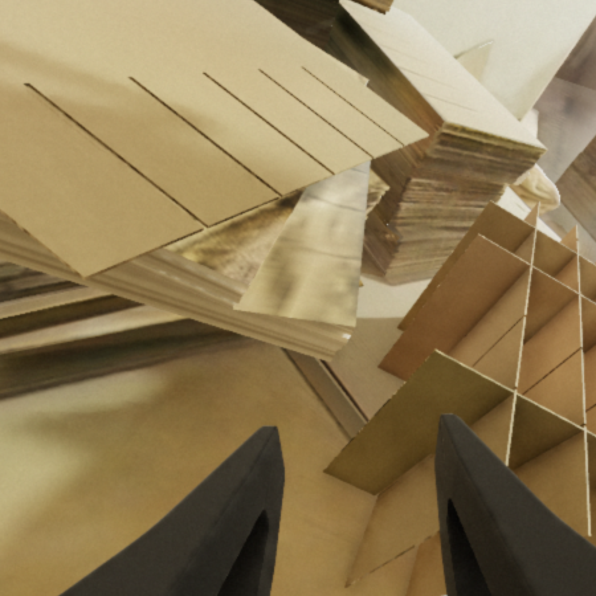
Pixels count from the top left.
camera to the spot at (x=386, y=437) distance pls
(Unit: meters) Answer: approx. 0.315 meters
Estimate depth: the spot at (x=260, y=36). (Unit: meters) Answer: approx. 0.385 meters
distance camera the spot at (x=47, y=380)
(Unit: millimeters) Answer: approx. 375 millimeters
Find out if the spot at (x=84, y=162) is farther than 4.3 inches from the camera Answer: yes
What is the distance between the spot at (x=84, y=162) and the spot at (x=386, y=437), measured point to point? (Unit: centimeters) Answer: approx. 24.5 centimeters
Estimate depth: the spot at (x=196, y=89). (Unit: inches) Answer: approx. 11.2 inches
